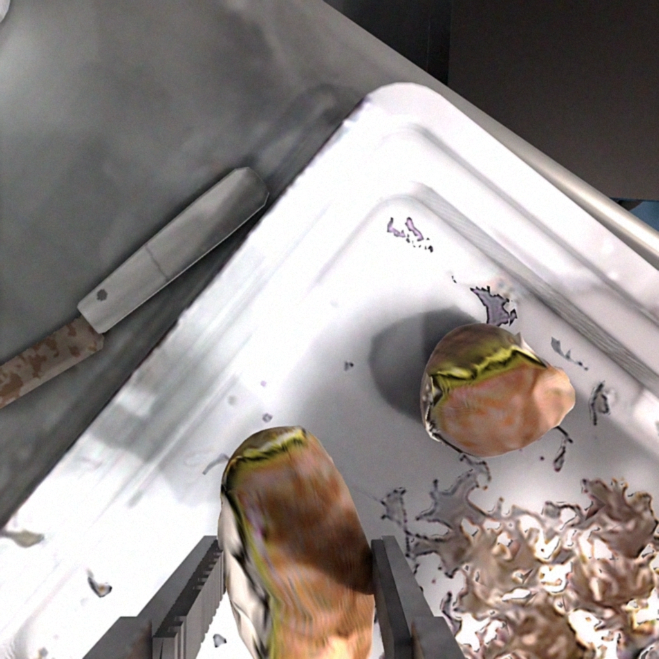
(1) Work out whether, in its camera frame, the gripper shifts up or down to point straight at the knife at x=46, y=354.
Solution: up
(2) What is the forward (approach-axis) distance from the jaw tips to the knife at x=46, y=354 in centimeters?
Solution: 8.4 centimeters
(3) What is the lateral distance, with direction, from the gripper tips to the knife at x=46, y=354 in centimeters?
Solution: left 11.4 centimeters
